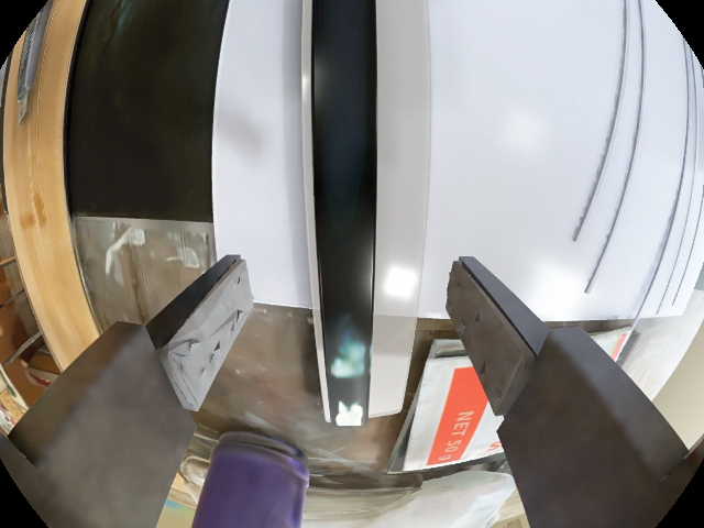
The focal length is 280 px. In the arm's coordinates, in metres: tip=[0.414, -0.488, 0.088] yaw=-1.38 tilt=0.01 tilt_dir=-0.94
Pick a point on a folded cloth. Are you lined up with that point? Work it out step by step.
Folded cloth: pixel (333, 493)
Where the gripper would land: (350, 231)
Error right in the image ≈ -0.018 m
Error up in the image ≈ -0.273 m
Image right, in the arm's axes = (cos(yaw), sin(yaw)) = (cos(-1.38), sin(-1.38)) = (0.190, -0.982)
Image up, in the arm's axes = (-sin(yaw), cos(yaw)) = (0.982, 0.190)
Move = error right × image right + error up × image up = -0.018 × (0.190, -0.982) + (-0.273) × (0.982, 0.190) = (-0.272, -0.034) m
Goal = tip + move = (0.414, -0.488) + (-0.272, -0.034) = (0.142, -0.522) m
Distance to move = √((-0.272)² + (-0.034)²) = 0.274 m
Lined up (within 0.02 m)? 0.274 ≥ 0.02, so no
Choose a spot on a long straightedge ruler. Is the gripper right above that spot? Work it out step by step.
Long straightedge ruler: pixel (360, 163)
Where the gripper would land: (350, 231)
Error right in the image ≈ 0.004 m
Error up in the image ≈ 0.029 m
Image right, in the arm's axes = (cos(yaw), sin(yaw)) = (cos(-1.38), sin(-1.38)) = (0.190, -0.982)
Image up, in the arm's axes = (-sin(yaw), cos(yaw)) = (0.982, 0.190)
Move = error right × image right + error up × image up = 0.004 × (0.190, -0.982) + 0.029 × (0.982, 0.190) = (0.029, 0.002) m
Goal = tip + move = (0.414, -0.488) + (0.029, 0.002) = (0.443, -0.486) m
Distance to move = √(0.029² + 0.002²) = 0.029 m
Lined up (within 0.02 m)? 0.029 ≥ 0.02, so no
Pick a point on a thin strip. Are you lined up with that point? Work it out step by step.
Thin strip: pixel (627, 184)
Where the gripper would land: (350, 231)
Error right in the image ≈ 0.183 m
Error up in the image ≈ 0.038 m
Image right, in the arm's axes = (cos(yaw), sin(yaw)) = (cos(-1.38), sin(-1.38)) = (0.190, -0.982)
Image up, in the arm's axes = (-sin(yaw), cos(yaw)) = (0.982, 0.190)
Move = error right × image right + error up × image up = 0.183 × (0.190, -0.982) + 0.038 × (0.982, 0.190) = (0.072, -0.172) m
Goal = tip + move = (0.414, -0.488) + (0.072, -0.172) = (0.486, -0.660) m
Distance to move = √(0.072² + (-0.172)²) = 0.186 m
Lined up (within 0.02 m)? 0.186 ≥ 0.02, so no
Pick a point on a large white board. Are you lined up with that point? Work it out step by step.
Large white board: pixel (515, 182)
Where the gripper would land: (350, 231)
Error right in the image ≈ 0.084 m
Error up in the image ≈ 0.024 m
Image right, in the arm's axes = (cos(yaw), sin(yaw)) = (cos(-1.38), sin(-1.38)) = (0.190, -0.982)
Image up, in the arm's axes = (-sin(yaw), cos(yaw)) = (0.982, 0.190)
Move = error right × image right + error up × image up = 0.084 × (0.190, -0.982) + 0.024 × (0.982, 0.190) = (0.040, -0.078) m
Goal = tip + move = (0.414, -0.488) + (0.040, -0.078) = (0.454, -0.566) m
Distance to move = √(0.040² + (-0.078)²) = 0.088 m
Lined up (within 0.02 m)? 0.088 ≥ 0.02, so no
